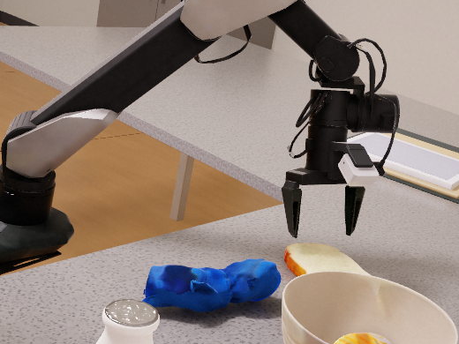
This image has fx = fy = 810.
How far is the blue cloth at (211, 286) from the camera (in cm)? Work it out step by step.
True span ≈ 5.1 cm
Opposite edges: (210, 268), (213, 310)
Apparent span = √((213 - 210)² + (310 - 268)²) = 42 px
Depth = focal length · true span / apparent span = 810 · 5.1 / 42 = 98.4 cm
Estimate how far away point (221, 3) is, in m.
1.04
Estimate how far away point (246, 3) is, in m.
1.04
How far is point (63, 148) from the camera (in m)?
1.09
